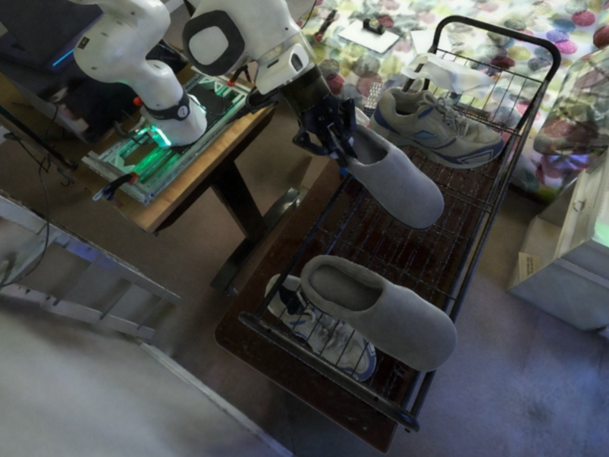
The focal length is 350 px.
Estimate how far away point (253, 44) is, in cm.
52.9
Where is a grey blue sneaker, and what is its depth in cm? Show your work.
Position in the image: (439, 137)
Opposite edges: (377, 102), (496, 156)
Apparent size = sqrt((496 - 377)^2 + (156 - 102)^2) = 131 px
Real size ≈ 25.6 cm
Depth = focal length * real size / apparent size = 350 * 25.6 / 131 = 68.4 cm
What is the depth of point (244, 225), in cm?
153.0
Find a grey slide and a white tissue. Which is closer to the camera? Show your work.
Grey slide: pixel (356, 288), depth ≈ 58.5 cm
White tissue: pixel (454, 81), depth ≈ 83.6 cm
Comparison: 58.5 < 83.6
Answer: grey slide
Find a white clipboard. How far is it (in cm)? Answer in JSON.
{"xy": [366, 36], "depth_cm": 200.1}
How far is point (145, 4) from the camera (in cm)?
81.4
